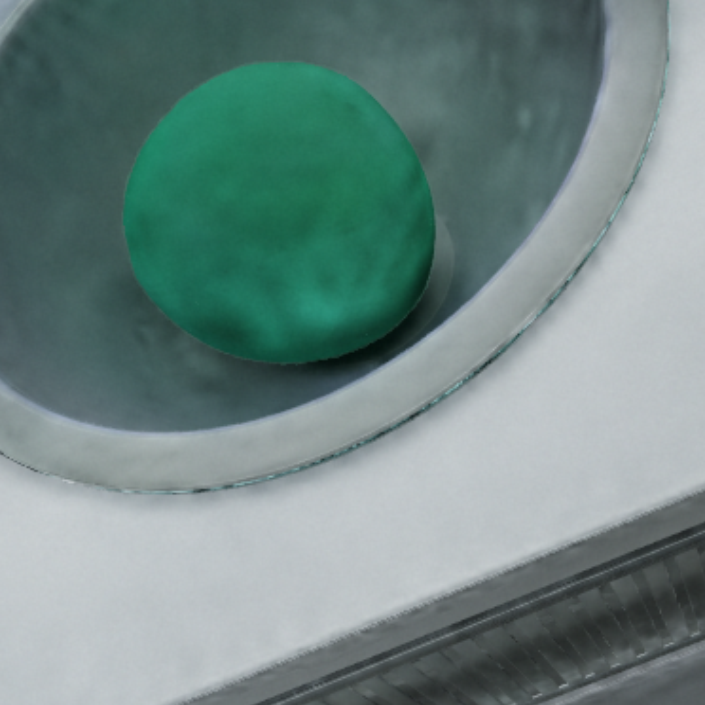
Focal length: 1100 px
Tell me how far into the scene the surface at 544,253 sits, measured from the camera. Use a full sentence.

The camera is separated from the surface at 544,253 by 178 mm.

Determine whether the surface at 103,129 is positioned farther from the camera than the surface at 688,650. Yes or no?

yes

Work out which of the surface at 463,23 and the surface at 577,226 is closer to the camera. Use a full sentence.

Between the surface at 463,23 and the surface at 577,226, the one that comes first in depth is the surface at 577,226.

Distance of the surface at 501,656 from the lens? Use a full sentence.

In this image, the depth of the surface at 501,656 is roughly 191 mm.

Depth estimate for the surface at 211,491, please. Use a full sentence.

The distance between the lens and the surface at 211,491 is 184 mm.

